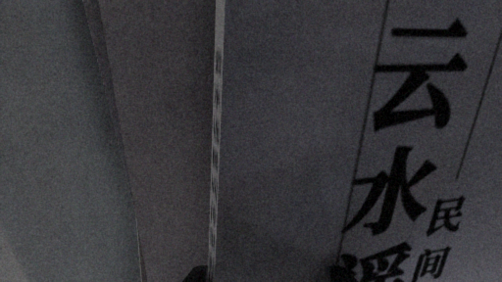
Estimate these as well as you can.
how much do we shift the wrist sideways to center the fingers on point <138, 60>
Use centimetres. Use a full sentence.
To be in line with point <138, 60>, the fingertips should slide 3.2 centimetres left.
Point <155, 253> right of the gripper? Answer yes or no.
no
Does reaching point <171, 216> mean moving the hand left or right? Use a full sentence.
To center on point <171, 216>, the arm must translate left.
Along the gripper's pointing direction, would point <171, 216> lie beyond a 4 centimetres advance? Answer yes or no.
no
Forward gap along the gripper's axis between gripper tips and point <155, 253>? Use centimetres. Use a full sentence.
Along the gripper's pointing direction, point <155, 253> lies ahead of the fingertips by 2.1 centimetres.
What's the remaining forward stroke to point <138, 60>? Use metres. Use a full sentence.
The forward distance from the fingertips along the tool axis to point <138, 60> is 0.026 metres.
